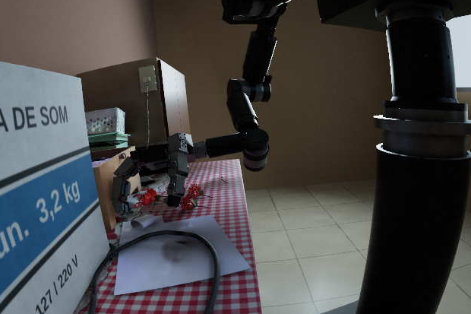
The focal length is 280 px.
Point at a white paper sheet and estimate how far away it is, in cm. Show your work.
Position in the image: (173, 262)
Edges: (117, 269), (210, 252)
Apparent size = √((210 - 117)² + (269 - 252)²) = 95 px
True size ≈ 16.3 cm
Depth = focal length × true size / apparent size = 280 × 16.3 / 95 = 48.0 cm
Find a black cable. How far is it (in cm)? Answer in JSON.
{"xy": [211, 302], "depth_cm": 32.8}
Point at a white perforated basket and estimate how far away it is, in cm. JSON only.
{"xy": [117, 115], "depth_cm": 92.1}
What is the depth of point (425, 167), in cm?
26.4
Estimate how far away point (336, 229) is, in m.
2.018
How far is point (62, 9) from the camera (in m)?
1.075
